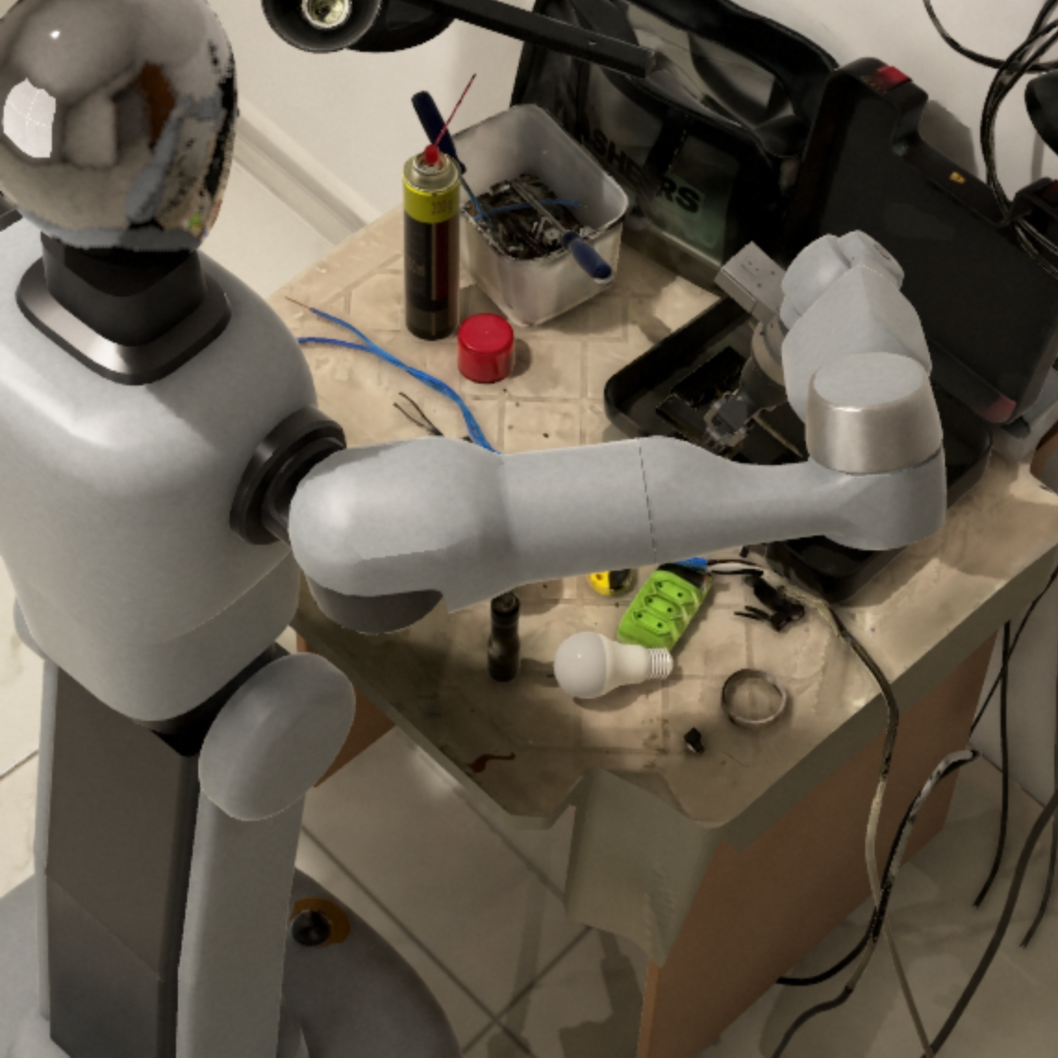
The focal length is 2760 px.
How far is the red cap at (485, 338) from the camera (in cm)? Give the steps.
Real span ≈ 6.7 cm
Edge pixels: (485, 313), (485, 383)
Apparent span = 383 - 313 = 70 px
Distance from the camera = focal length × real span / apparent span = 2760 × 6.7 / 70 = 264.2 cm
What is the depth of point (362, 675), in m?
2.42
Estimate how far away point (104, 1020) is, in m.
2.50
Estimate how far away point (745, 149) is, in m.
2.60
